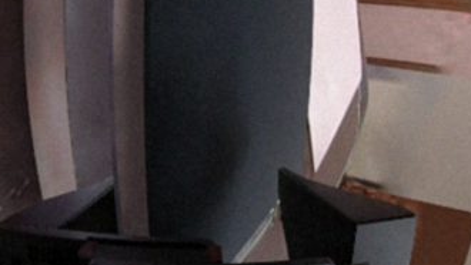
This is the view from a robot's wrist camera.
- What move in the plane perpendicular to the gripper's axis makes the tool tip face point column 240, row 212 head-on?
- Right: 1.8 centimetres, down: 1.6 centimetres.
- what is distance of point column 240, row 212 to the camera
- 17.2 centimetres.
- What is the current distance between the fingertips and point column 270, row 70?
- 8.2 centimetres.
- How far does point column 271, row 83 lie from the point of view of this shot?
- 19.3 centimetres.
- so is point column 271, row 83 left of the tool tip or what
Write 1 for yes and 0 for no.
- 0
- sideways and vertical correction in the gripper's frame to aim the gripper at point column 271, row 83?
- Right: 3.8 centimetres, up: 5.5 centimetres.
